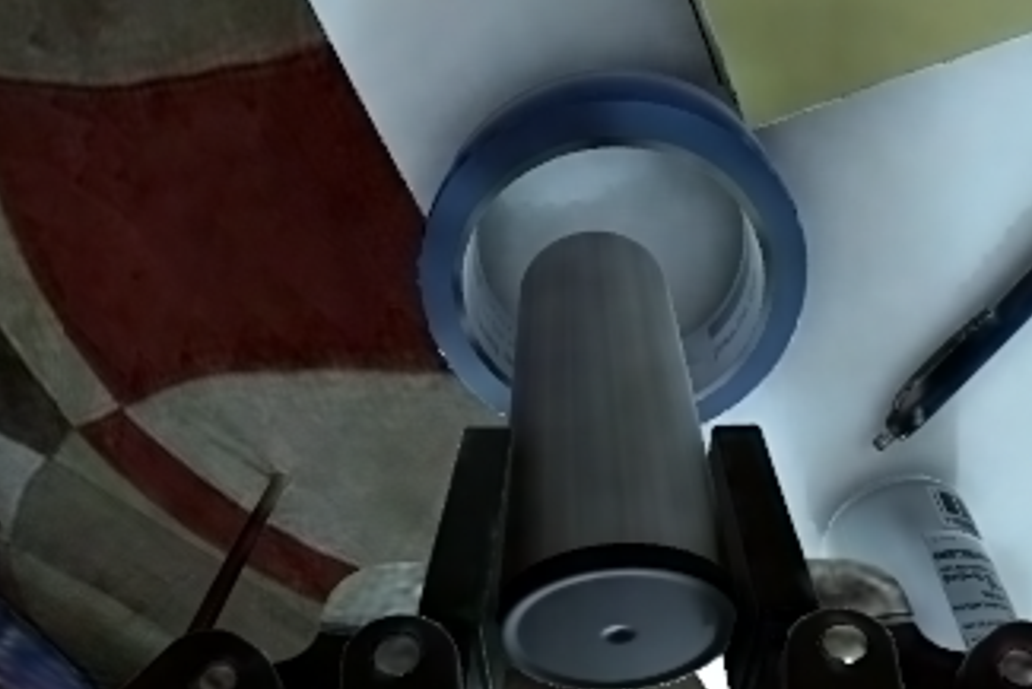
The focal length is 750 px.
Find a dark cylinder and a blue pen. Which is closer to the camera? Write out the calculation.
Dark cylinder: pixel (633, 458), depth ~ 9.3 cm
Blue pen: pixel (912, 411), depth ~ 21.5 cm
Comparison: 9.3 < 21.5
Answer: dark cylinder
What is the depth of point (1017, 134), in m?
0.18
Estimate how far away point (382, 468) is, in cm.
78.6
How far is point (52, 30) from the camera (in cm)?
53.3
